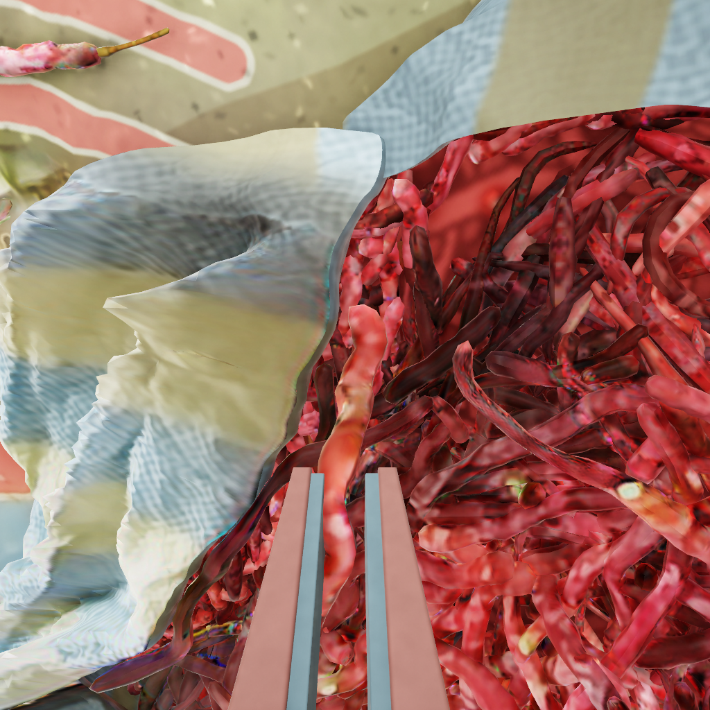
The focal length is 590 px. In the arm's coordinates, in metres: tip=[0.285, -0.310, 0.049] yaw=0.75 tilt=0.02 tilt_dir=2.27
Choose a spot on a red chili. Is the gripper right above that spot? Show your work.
Red chili: at (700, 407)
Going straight down, the gripper lands at: (349, 301)
Offset right in the image: about 0.114 m
Offset up in the image: about -0.005 m
Image right, in the arm's axes = (cos(yaw), sin(yaw)) = (cos(0.75), sin(0.75)) = (0.732, 0.682)
Image up, in the arm's axes = (-sin(yaw), cos(yaw)) = (-0.682, 0.732)
Move = offset right * image right + offset up * image up = 0.114 * (0.732, 0.682) + (-0.005) * (-0.682, 0.732) = (0.087, 0.074) m
New position = tip + move = (0.285, -0.310) + (0.087, 0.074) = (0.372, -0.236) m
Distance to move = sqrt(0.087^2 + 0.074^2) = 0.114 m
Lined up (within 0.02 m)? 0.114 >= 0.02, so no
